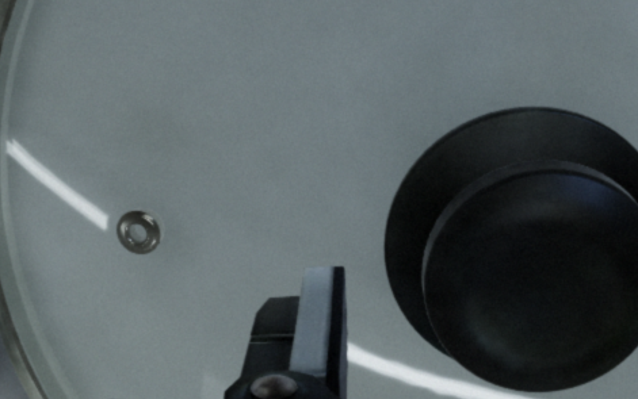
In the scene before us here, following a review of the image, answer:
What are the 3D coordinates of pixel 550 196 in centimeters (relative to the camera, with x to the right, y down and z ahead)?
(4.2, 0.0, 17.3)

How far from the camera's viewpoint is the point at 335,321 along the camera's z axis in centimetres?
13.5

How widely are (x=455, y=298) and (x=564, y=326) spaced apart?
21mm

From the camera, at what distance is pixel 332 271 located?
0.15 metres

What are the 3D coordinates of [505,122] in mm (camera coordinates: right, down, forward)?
(37, -15, 190)

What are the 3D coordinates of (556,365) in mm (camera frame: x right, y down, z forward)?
(45, 31, 181)

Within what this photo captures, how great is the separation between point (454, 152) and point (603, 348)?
0.05m

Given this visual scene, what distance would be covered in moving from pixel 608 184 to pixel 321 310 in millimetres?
67

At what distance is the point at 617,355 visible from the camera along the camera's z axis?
0.18m

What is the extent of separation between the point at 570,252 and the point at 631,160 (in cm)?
3.1

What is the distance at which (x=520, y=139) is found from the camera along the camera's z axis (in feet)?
0.62

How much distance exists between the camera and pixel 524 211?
173 millimetres

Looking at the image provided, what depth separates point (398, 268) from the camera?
20.1 centimetres

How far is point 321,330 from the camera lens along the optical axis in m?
0.13

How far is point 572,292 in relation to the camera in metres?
0.18

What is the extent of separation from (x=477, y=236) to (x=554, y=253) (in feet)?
0.05

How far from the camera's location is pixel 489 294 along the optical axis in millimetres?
177

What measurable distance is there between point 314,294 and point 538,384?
0.06m
